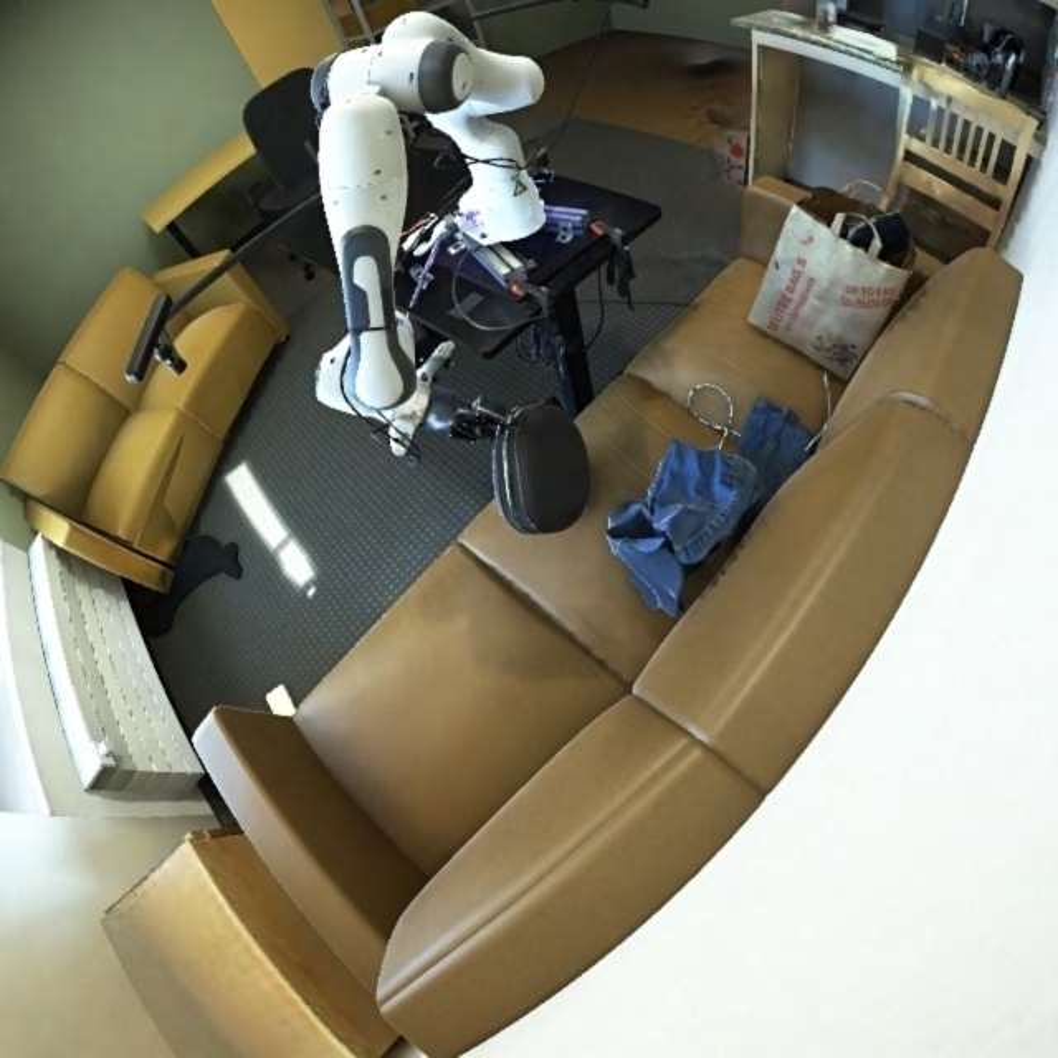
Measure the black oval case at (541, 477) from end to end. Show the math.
Real span ≈ 24.3 cm
Edges: (541, 400), (541, 533)
Span in the image = 533 - 400 = 133 px
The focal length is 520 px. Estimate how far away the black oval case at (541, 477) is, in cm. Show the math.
Depth = focal length · real span / span in the image = 520 · 24.3 / 133 = 95.0 cm
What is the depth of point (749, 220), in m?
1.176
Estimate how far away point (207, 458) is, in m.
1.935
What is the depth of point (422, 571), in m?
1.635
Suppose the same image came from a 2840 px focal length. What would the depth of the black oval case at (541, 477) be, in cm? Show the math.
Depth = focal length · real span / span in the image = 2840 · 24.3 / 133 = 518.9 cm
